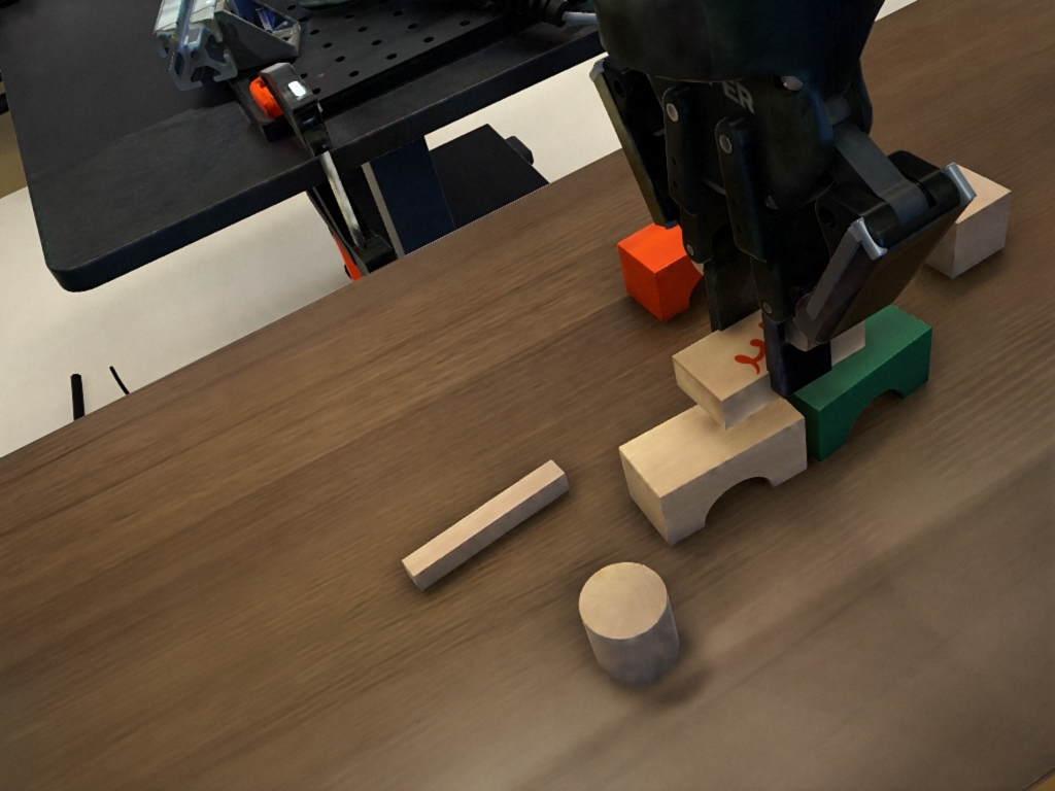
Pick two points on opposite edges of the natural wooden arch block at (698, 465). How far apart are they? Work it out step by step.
Actual size ≈ 6.7 cm
Opposite edges: (635, 501), (797, 410)
Size in pixels = √((797 - 635)² + (501 - 410)²) = 186 px
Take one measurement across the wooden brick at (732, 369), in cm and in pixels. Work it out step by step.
Actual size ≈ 3.2 cm
Opposite edges: (711, 333), (756, 410)
Size in pixels = √((756 - 711)² + (410 - 333)²) = 89 px
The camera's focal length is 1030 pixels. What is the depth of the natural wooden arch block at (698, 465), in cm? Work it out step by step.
Depth = focal length · actual size / size in pixels = 1030 · 6.7 / 186 = 37.1 cm
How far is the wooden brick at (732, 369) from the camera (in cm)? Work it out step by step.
Depth = focal length · actual size / size in pixels = 1030 · 3.2 / 89 = 37.0 cm
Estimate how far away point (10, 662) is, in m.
0.407
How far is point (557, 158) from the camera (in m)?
1.831
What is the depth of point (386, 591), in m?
0.390
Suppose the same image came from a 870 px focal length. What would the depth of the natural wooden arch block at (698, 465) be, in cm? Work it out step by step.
Depth = focal length · actual size / size in pixels = 870 · 6.7 / 186 = 31.3 cm
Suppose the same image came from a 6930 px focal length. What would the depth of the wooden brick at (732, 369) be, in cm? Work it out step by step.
Depth = focal length · actual size / size in pixels = 6930 · 3.2 / 89 = 249.2 cm
